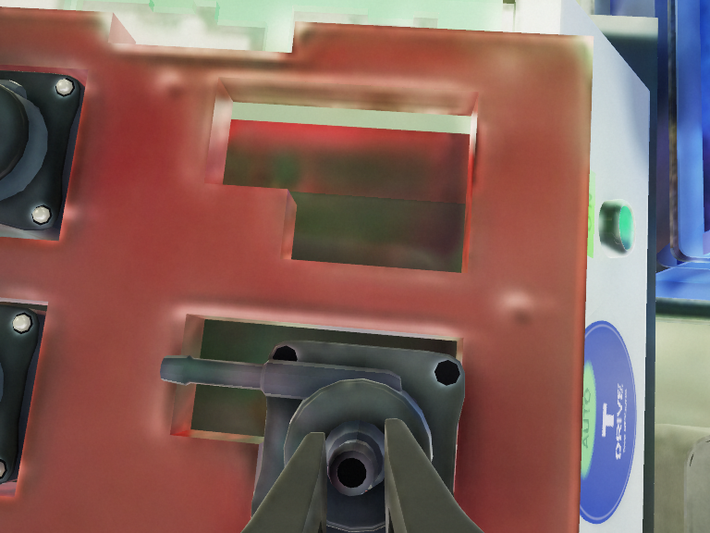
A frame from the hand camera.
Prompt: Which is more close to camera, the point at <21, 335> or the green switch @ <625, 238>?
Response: point at <21, 335>

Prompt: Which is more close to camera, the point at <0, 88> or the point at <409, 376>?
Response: point at <409, 376>

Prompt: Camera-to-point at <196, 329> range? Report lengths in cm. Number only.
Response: 15.8

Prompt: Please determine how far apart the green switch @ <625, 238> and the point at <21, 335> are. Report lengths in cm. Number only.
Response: 26.5

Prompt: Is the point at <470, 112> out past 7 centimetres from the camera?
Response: Yes.

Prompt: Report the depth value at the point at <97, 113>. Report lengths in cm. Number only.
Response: 16.0

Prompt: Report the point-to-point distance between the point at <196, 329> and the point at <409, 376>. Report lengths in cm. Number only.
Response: 5.9

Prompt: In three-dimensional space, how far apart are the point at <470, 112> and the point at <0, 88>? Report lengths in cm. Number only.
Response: 12.0

